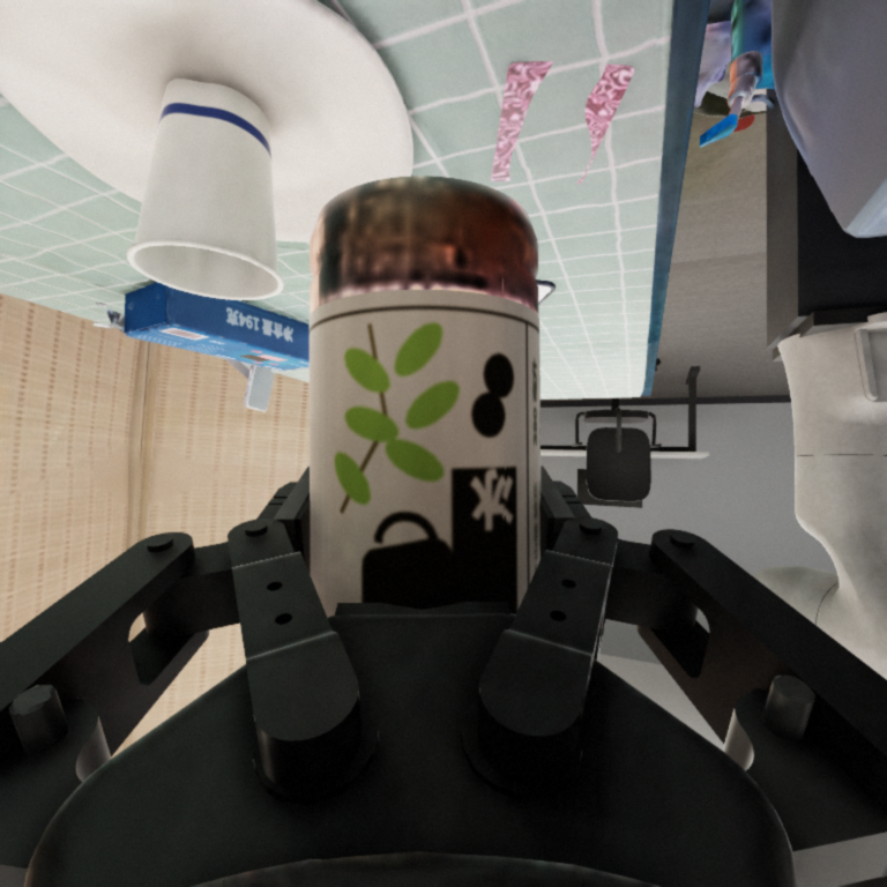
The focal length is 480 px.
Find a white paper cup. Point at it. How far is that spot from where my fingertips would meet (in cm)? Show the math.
Where the fingertips would meet: pixel (426, 496), depth ≈ 15.3 cm
White paper cup: pixel (205, 177), depth ≈ 21.8 cm
Ahead = object depth - fingertip depth = 21.8 - 15.3 = 6.5 cm
Right of the fingertips ≈ -10.2 cm
Down from the fingertips ≈ -13.7 cm
Total distance = √(ahead² + right² + down²) = √(6.5² + (-10.2)² + (-13.7)²) = 18.3 cm
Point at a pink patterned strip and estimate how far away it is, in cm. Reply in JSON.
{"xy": [531, 75], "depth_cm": 21.7}
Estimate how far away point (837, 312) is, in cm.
50.2
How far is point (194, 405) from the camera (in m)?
1.14
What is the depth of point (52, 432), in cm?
81.9
